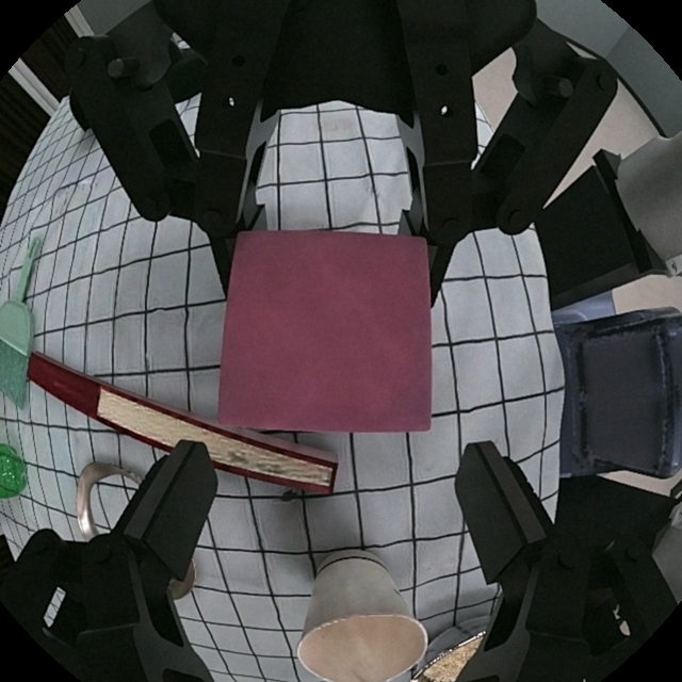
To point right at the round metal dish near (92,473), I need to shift 215 millimetres left and 108 millimetres down.
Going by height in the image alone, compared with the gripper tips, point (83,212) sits higher.
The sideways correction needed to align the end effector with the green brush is 345 millimetres left.
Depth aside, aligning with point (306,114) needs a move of 32 millimetres left and 184 millimetres up.
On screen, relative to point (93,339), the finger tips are lower.
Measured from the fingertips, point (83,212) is 356 millimetres away.
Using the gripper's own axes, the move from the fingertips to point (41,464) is 318 millimetres left, 123 millimetres down and 52 millimetres forward.
